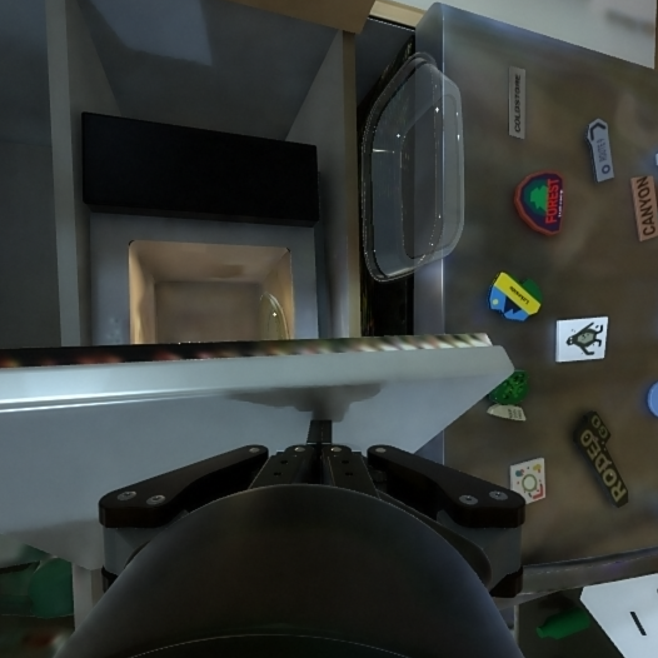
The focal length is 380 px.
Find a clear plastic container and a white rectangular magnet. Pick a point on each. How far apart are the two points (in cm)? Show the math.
Clear plastic container: pixel (415, 192), depth ≈ 46.3 cm
White rectangular magnet: pixel (584, 339), depth ≈ 48.9 cm
Difference across the image ≈ 28.8 cm
Depth difference = 48.9 − 46.3 = 2.6 cm
Straight-line distance = √(difference across the image² + depth difference²) = √(28.8² + 2.6²) = 28.9 cm
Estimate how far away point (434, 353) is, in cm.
19.3
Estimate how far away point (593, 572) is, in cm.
47.2
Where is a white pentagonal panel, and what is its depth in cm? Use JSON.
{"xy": [646, 619], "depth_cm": 90.4}
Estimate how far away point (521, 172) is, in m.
0.452
